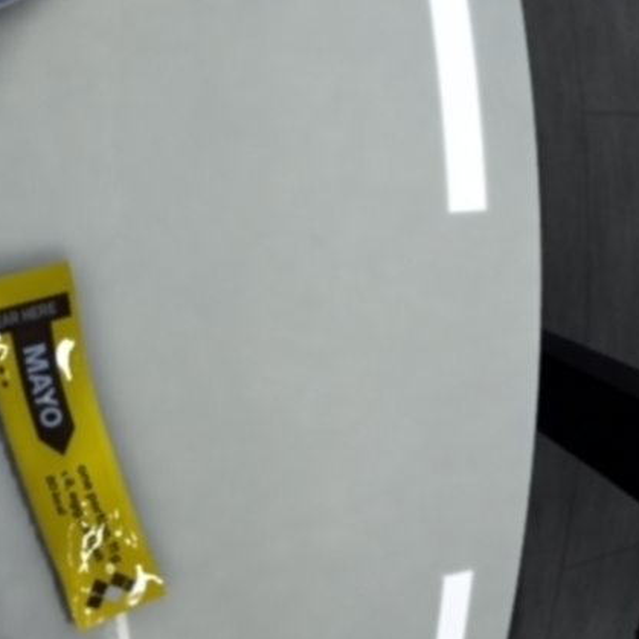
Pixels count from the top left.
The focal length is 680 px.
Q: Relative to the camera, is the spot at pixel (x=61, y=494) nearer than the spot at pixel (x=539, y=121)? (yes/no)
A: yes
Q: How far from the camera would you say the spot at pixel (x=577, y=555) is (cm)? Number only.
A: 136.6
Q: The yellow packet @ (x=101, y=520) nearer to the lens than the spot at pixel (x=610, y=353)? (yes/no)
A: yes
Q: How far does the spot at pixel (x=534, y=77) lie from the point of view of this shot (cm)? Number only.
A: 112.7
Q: How big is the depth gap between the spot at pixel (x=635, y=618) and the spot at pixel (x=592, y=319) (cm)? Number only.
A: 22.9
Q: Distance between the spot at pixel (x=610, y=353) and the spot at pixel (x=592, y=319) please
Answer in cm. Number only.
A: 8.9
Q: Estimate the true distance between the spot at pixel (x=539, y=121) and the yellow packet @ (x=101, y=520). Answer in cm. Number only.
A: 113.7
Q: Distance, the spot at pixel (x=61, y=494) to the spot at pixel (x=534, y=77) (cm)? Number only.
A: 115.5
